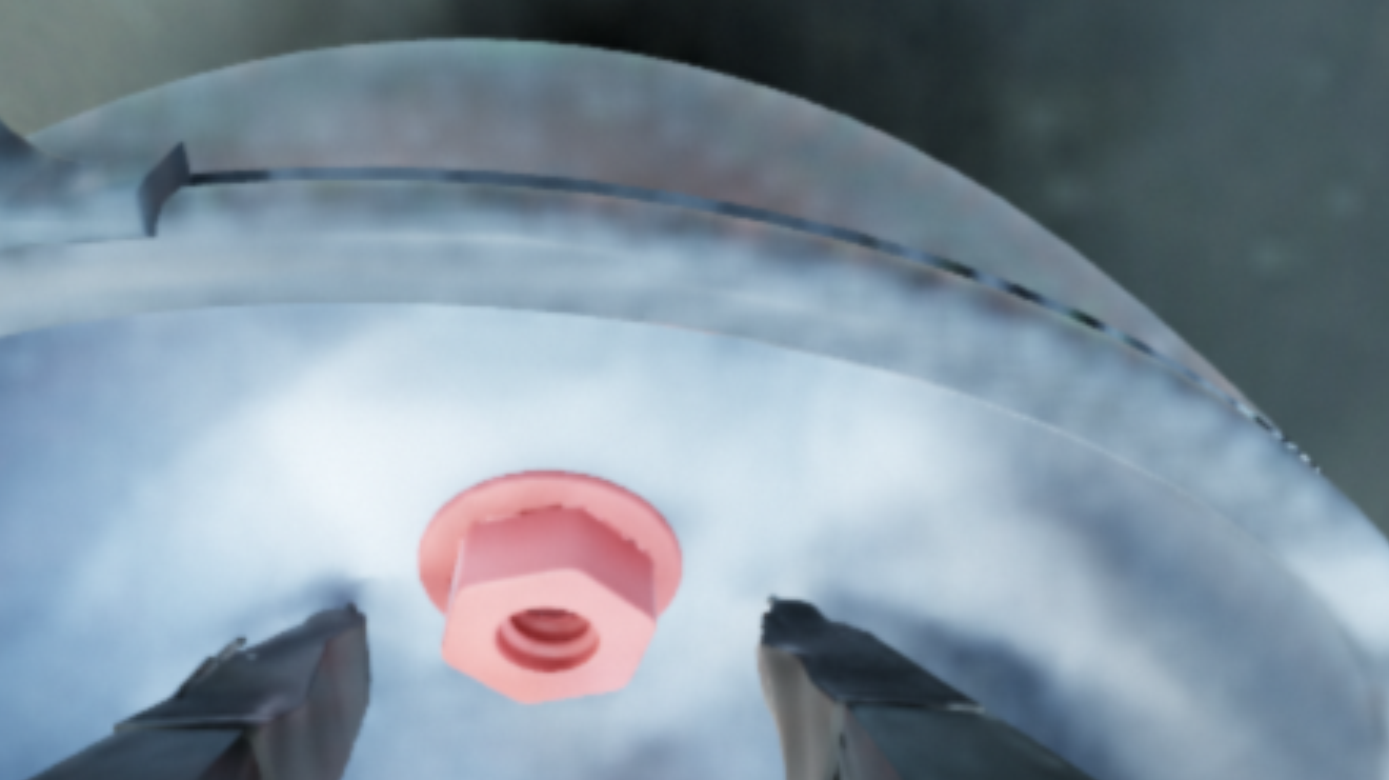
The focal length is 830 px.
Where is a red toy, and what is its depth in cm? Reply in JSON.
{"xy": [595, 570], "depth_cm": 9.4}
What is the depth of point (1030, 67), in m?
0.074
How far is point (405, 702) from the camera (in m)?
0.121
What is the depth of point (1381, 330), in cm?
9.2
